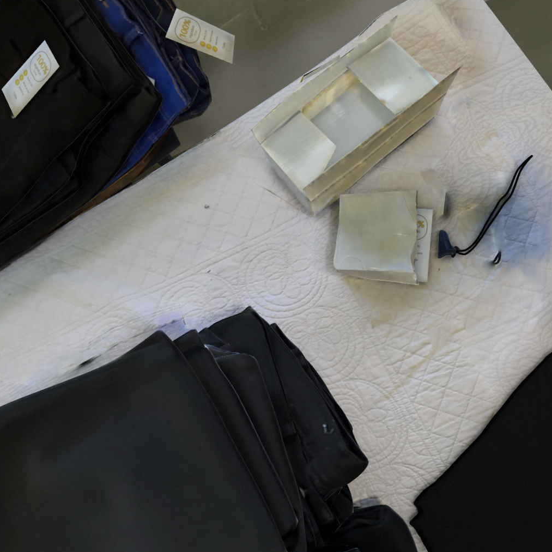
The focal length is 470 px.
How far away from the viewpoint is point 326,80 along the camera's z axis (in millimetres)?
607

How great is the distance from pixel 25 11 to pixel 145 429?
0.641 meters

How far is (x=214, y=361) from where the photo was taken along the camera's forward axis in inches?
16.83

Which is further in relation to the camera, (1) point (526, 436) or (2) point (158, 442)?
(1) point (526, 436)

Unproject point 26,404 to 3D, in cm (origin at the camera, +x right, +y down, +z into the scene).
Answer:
(-18.8, 9.7, 35.2)

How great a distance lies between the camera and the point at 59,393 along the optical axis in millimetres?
358

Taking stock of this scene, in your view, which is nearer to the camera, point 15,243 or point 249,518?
point 249,518

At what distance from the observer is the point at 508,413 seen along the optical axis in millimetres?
572

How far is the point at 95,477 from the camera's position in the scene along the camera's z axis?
36.2cm

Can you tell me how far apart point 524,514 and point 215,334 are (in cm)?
42.2

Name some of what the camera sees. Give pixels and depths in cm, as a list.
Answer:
- open white cardboard box (289,122): 62.2 cm
- dark blue plastic cap (444,249): 63.0 cm

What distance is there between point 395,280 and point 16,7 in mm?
665

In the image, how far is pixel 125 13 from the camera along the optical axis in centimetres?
67.1

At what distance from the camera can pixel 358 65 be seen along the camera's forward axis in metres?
0.610

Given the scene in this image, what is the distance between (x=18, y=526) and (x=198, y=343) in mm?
197

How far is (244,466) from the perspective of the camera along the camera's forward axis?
374 mm

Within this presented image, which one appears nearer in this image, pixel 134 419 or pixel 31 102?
pixel 134 419

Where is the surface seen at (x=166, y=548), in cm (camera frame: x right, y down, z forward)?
(-8.3, 20.6, 35.3)
